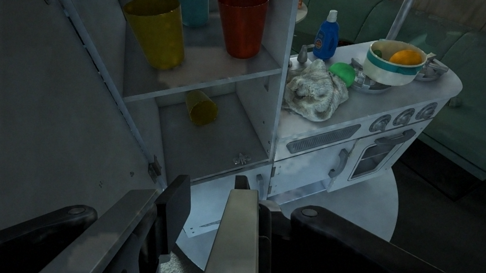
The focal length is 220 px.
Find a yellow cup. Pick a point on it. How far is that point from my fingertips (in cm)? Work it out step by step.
Where the fingertips would meet: pixel (213, 193), depth ≈ 12.4 cm
Yellow cup: pixel (157, 22), depth ≈ 28.7 cm
Ahead = object depth − fingertip depth = 28.7 − 12.4 = 16.3 cm
Right of the fingertips ≈ -9.3 cm
Down from the fingertips ≈ -17.8 cm
Straight-line distance = √(ahead² + right² + down²) = √(16.3² + (-9.3)² + (-17.8)²) = 25.9 cm
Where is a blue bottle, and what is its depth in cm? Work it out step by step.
Position in the image: (326, 41)
Opposite edges: (318, 31), (338, 38)
Apparent size = √((338 − 318)² + (38 − 31)²) = 21 px
Actual size ≈ 6.0 cm
Depth = focal length × actual size / apparent size = 220 × 6.0 / 21 = 62.9 cm
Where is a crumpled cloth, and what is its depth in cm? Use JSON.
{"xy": [316, 93], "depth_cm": 51.0}
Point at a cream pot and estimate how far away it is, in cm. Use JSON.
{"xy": [386, 72], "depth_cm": 51.8}
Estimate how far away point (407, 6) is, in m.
0.64
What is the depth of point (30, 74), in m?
0.17
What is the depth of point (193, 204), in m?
0.56
